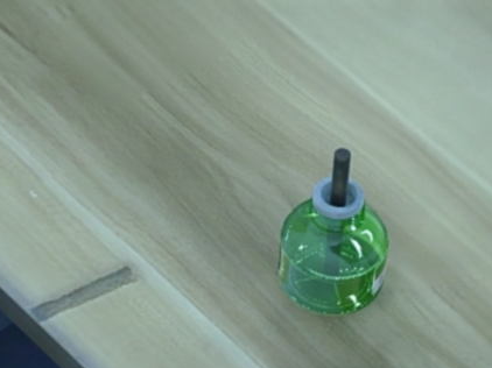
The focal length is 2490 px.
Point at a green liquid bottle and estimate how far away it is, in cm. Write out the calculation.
Pixel: (348, 261)
Endpoints: (281, 229), (386, 233)
Span in the image = √((386 - 281)² + (233 - 229)²) = 105 px
True span ≈ 4.4 cm
Distance from the camera = focal length × true span / span in the image = 2490 × 4.4 / 105 = 104.3 cm
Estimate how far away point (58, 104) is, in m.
1.120
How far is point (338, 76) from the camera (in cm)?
114.3
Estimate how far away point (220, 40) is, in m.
1.153
